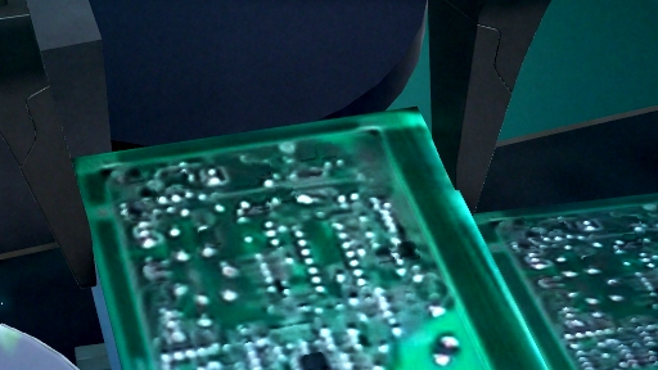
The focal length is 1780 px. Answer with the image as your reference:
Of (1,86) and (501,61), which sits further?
(501,61)

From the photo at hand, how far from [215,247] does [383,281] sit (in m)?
0.038

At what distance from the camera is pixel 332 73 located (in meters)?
1.023

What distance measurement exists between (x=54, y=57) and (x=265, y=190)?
0.629 feet

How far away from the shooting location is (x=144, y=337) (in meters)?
0.366

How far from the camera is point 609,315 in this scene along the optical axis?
16.58 inches

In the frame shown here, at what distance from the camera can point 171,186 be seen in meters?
0.400

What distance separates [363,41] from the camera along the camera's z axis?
104.2 cm

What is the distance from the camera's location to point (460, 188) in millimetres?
402

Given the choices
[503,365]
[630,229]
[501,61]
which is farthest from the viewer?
[630,229]

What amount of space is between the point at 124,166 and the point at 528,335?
102 mm

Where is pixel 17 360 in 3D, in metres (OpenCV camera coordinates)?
(-0.065, 0.037, 0.371)

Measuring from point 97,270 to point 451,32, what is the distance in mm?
95

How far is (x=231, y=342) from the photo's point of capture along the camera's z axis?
0.365 meters

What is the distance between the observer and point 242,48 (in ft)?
3.398

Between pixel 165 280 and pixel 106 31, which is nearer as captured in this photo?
pixel 165 280

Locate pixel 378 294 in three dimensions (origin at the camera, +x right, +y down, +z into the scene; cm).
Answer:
(1.0, 2.3, 37.6)

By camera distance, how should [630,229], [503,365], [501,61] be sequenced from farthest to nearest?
1. [630,229]
2. [501,61]
3. [503,365]

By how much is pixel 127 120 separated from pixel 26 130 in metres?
0.627

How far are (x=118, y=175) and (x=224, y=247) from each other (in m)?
0.034

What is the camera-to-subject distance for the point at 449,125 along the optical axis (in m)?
0.403

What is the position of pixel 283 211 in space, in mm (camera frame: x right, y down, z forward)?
(-10, 6, 396)

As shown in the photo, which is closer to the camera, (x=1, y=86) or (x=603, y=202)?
(x=1, y=86)
